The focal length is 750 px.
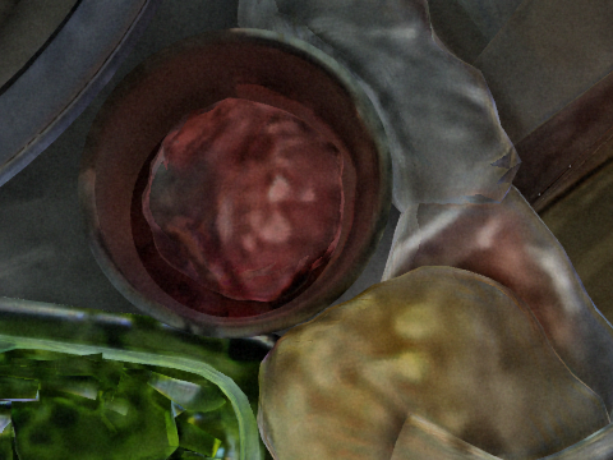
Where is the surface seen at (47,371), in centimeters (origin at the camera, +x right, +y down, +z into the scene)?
(-9.8, 5.3, 28.0)

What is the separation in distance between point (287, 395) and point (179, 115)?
0.144 metres

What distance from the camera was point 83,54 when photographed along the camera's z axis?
189 mm

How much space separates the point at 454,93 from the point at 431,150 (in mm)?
23

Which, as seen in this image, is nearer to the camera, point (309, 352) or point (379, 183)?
point (309, 352)

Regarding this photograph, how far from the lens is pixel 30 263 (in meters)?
0.336

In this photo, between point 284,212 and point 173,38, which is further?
point 173,38

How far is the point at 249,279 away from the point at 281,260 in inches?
0.66

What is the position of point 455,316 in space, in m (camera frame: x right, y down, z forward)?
(0.051, 0.030, 0.259)

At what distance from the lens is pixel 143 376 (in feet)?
0.941

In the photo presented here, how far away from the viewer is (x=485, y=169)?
0.952ft

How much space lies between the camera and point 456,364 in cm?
25.3

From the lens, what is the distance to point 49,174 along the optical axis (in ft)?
1.123

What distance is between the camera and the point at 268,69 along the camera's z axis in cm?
30.8

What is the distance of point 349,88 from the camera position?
287mm

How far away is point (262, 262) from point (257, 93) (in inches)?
3.25

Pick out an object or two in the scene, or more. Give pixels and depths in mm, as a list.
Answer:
- large metal vessel [17,139]: 185 mm
- pink minced meat [221,175]: 299 mm

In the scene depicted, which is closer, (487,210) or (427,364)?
(427,364)
